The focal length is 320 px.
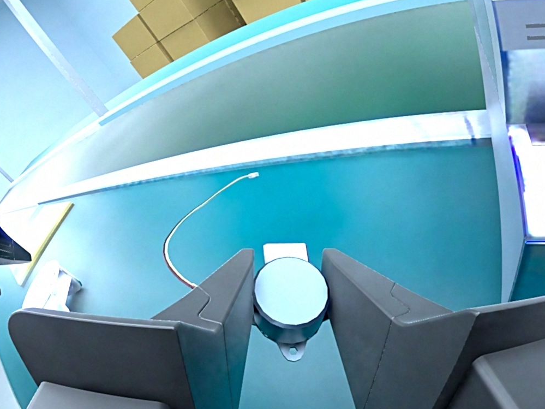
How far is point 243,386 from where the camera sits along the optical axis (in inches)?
7.68

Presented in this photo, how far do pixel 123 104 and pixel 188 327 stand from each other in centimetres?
126.2

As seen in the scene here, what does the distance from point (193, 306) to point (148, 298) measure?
0.278m

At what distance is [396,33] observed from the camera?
1.460 ft

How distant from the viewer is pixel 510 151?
110mm

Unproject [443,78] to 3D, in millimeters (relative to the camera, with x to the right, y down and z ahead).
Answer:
(190, -144, 310)

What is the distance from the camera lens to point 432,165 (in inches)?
9.54

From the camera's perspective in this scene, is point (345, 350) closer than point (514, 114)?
Yes

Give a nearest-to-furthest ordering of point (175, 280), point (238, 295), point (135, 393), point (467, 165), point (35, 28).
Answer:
point (135, 393)
point (238, 295)
point (467, 165)
point (175, 280)
point (35, 28)

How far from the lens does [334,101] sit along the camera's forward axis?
14.97 inches

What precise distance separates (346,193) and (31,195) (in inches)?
62.49

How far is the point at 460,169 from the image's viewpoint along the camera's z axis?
8.86 inches

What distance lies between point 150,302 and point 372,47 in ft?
1.509

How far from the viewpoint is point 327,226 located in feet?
0.841

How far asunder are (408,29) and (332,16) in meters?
0.198

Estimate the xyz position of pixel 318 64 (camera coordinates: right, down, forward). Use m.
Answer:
(0.074, -0.227, 0.488)

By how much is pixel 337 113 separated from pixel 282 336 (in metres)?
0.312

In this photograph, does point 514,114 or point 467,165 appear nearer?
point 514,114

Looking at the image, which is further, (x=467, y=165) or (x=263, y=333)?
(x=467, y=165)

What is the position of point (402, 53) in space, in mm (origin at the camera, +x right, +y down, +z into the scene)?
(177, -210, 390)

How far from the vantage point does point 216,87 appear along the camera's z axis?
67.0 centimetres

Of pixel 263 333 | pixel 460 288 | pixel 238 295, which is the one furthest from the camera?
pixel 460 288

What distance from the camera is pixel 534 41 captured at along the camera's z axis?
82 mm
